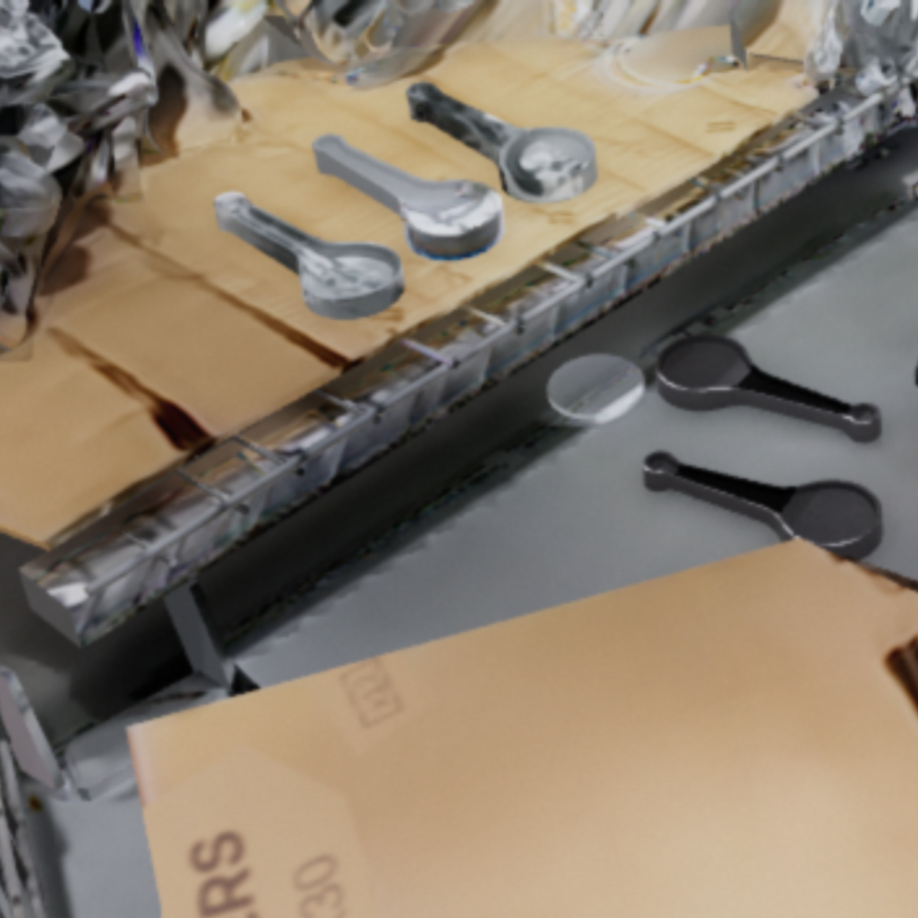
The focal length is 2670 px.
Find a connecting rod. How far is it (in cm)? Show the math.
Location: (843, 521)
Opposite edges: (642, 478), (883, 526)
Apparent size = √((883 − 642)² + (526 − 478)²) = 246 px
Physical size ≈ 14.2 cm
Distance = focal length × physical size ÷ apparent size = 2670 × 14.2 ÷ 246 = 154.1 cm
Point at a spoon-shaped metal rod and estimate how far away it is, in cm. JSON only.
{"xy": [349, 276], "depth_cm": 143.3}
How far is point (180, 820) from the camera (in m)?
1.022
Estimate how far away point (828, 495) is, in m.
1.460
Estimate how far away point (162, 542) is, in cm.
130.1
